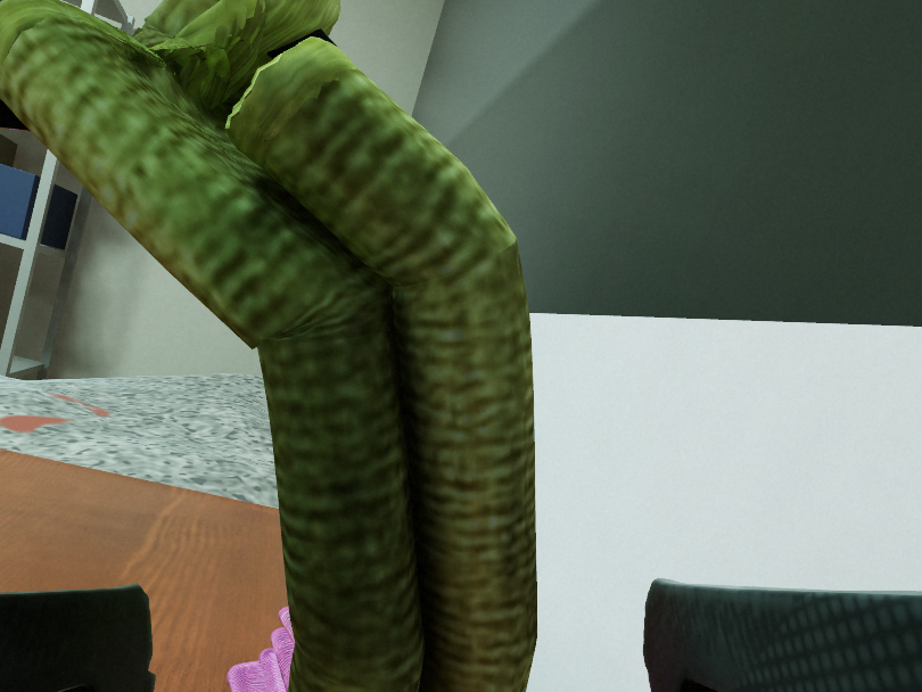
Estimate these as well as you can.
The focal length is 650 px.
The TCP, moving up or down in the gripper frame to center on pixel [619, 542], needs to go 12.2 centimetres down.
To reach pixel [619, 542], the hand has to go right.
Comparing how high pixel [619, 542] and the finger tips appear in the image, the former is higher.
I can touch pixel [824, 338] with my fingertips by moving 21.7 centimetres to the right, 3.3 centimetres up and 27.7 centimetres forward.
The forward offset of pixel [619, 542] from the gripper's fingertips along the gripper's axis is 38.8 centimetres.
